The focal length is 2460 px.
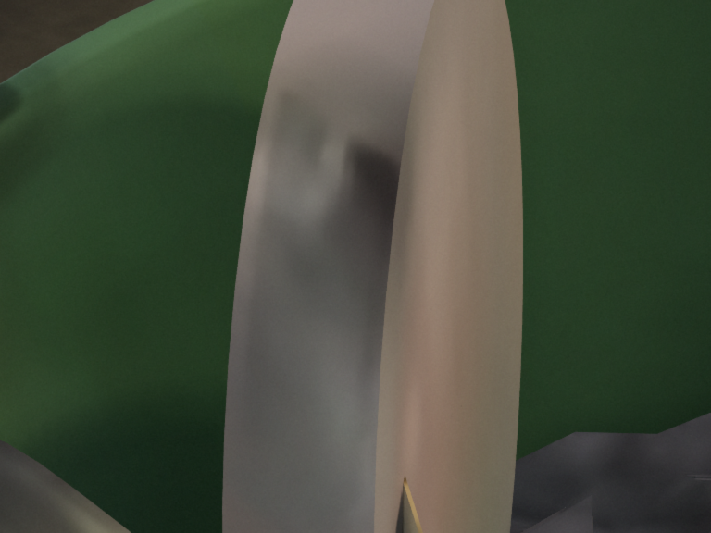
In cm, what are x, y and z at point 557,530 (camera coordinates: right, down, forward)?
(5.2, 6.8, 63.4)

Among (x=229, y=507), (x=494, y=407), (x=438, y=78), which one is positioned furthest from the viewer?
(x=494, y=407)

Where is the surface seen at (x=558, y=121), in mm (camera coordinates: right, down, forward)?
(55, -39, 664)

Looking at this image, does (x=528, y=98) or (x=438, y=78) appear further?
(x=528, y=98)

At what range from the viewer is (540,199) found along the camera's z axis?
0.673m

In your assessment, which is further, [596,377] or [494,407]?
[596,377]

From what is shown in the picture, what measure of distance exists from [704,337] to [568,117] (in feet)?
0.273

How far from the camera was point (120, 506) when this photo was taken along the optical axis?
1.973 feet

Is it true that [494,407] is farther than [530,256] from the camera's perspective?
No

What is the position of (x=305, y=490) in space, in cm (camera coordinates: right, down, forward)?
(-0.9, 4.1, 44.5)

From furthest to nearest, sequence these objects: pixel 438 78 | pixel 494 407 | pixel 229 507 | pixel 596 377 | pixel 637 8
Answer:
1. pixel 596 377
2. pixel 637 8
3. pixel 494 407
4. pixel 438 78
5. pixel 229 507

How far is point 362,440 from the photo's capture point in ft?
1.452

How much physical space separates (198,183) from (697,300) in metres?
0.161

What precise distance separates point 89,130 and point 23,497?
0.223 m

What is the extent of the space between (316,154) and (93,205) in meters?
0.147

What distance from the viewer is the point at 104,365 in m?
0.599

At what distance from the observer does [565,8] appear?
2.133 ft

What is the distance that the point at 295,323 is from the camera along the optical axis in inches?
17.62

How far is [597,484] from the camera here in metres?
0.666

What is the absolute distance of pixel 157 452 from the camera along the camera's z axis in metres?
0.614

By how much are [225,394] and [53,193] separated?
0.261 ft

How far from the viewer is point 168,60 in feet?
1.985

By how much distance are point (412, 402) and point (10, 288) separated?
13.2 cm
